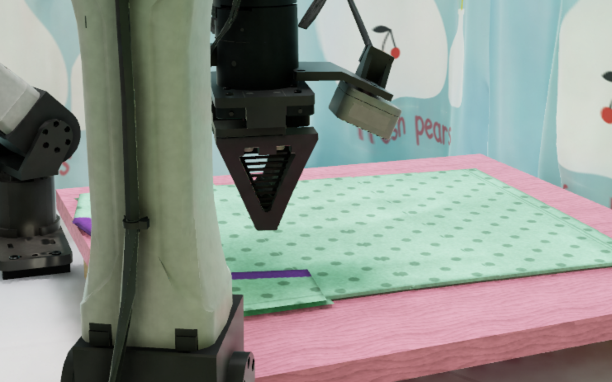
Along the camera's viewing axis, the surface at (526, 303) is 69 cm out.
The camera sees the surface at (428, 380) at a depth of 76 cm.
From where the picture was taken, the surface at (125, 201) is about 42 cm away.
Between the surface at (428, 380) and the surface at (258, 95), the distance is 28 cm.
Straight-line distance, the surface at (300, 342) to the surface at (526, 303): 18 cm.
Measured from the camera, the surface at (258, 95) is 64 cm away.
